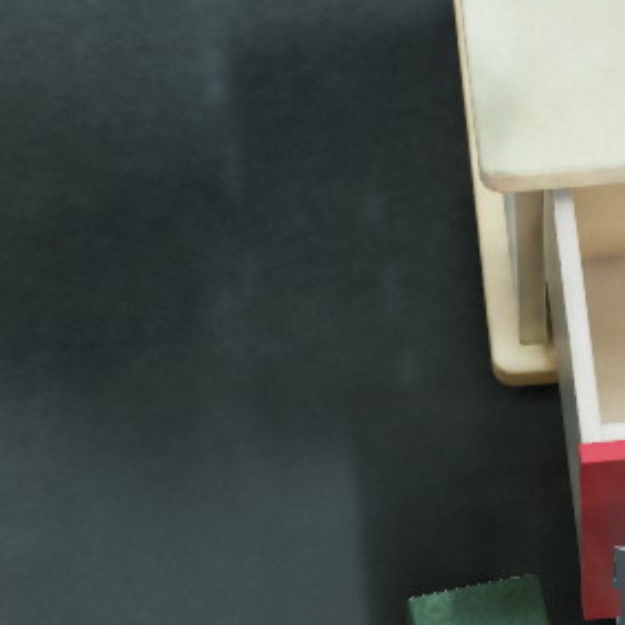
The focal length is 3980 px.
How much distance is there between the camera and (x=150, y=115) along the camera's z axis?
124.6 centimetres

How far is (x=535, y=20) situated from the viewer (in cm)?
112.0

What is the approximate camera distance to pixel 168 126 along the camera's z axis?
1.24 metres

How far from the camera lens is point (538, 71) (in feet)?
3.64

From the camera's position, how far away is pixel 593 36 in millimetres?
1116

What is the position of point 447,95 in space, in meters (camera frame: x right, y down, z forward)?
(0.042, -0.068, 1.244)

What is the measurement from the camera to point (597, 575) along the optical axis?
1104 mm

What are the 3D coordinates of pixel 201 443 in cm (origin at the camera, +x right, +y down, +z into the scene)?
(-3.3, 3.9, 117.8)

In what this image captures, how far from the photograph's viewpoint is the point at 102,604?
1149 millimetres

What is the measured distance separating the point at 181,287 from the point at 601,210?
0.13 m

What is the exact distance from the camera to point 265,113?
1.24 metres

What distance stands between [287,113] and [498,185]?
161mm

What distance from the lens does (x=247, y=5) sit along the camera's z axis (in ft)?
4.16

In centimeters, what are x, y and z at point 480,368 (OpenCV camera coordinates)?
(5.0, 1.7, 118.6)
